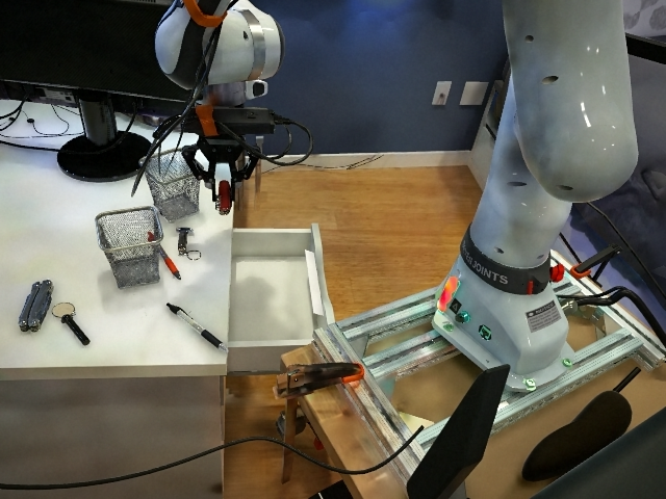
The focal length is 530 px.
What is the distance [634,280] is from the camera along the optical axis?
159.4cm

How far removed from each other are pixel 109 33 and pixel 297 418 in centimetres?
77.1

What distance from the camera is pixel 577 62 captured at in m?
0.502

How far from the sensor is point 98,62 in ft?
3.340

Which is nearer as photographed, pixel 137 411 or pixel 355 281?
pixel 137 411

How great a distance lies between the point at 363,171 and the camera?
2602 mm

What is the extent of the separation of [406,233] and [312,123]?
2.156 ft

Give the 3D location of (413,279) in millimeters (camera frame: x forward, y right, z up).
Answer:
(2075, 317, -117)

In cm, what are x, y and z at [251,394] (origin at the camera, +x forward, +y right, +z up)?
(161.3, -25.0, -44.4)

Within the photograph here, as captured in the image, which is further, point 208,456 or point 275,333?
point 208,456

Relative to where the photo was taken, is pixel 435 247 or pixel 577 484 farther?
pixel 435 247

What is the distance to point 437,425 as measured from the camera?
69.0cm

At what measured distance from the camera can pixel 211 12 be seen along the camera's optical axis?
629mm

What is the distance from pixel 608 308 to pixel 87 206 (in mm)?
986

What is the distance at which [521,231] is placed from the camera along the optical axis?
658 mm

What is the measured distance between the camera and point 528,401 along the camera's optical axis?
28.85 inches

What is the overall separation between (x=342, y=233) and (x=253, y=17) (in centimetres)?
152.9
